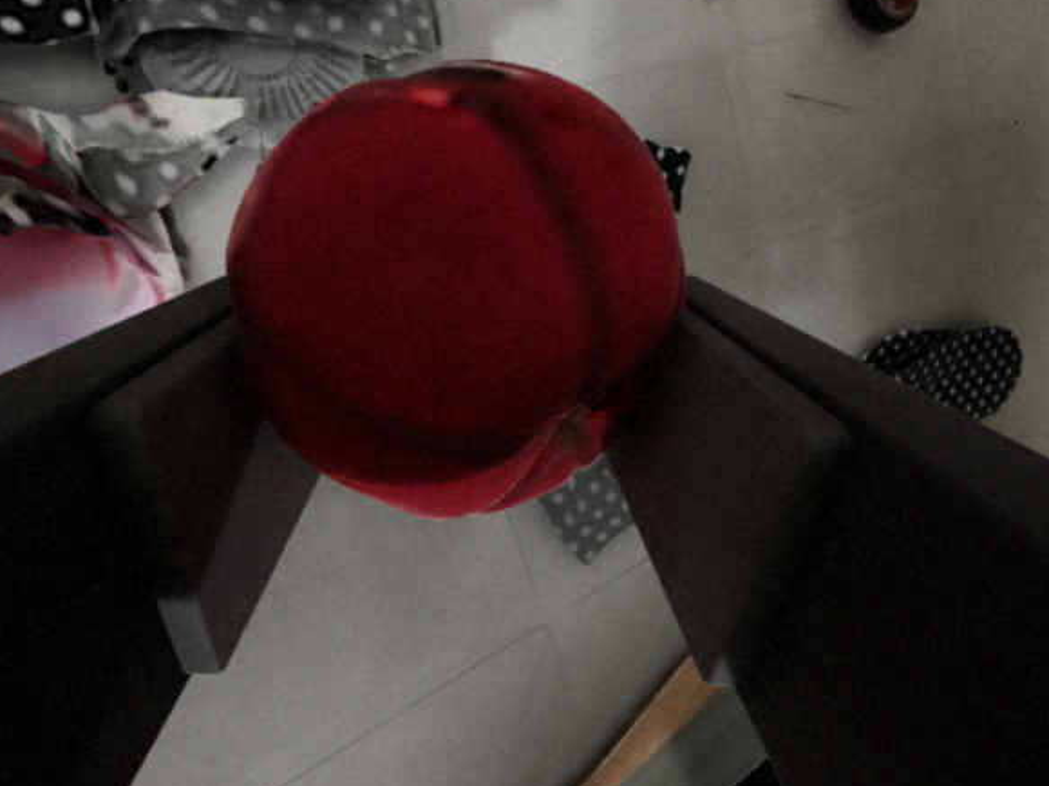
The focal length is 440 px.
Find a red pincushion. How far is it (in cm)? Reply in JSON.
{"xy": [442, 199], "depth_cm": 3.1}
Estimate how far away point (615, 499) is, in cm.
15.4
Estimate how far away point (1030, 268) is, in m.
0.241
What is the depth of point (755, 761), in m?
0.199
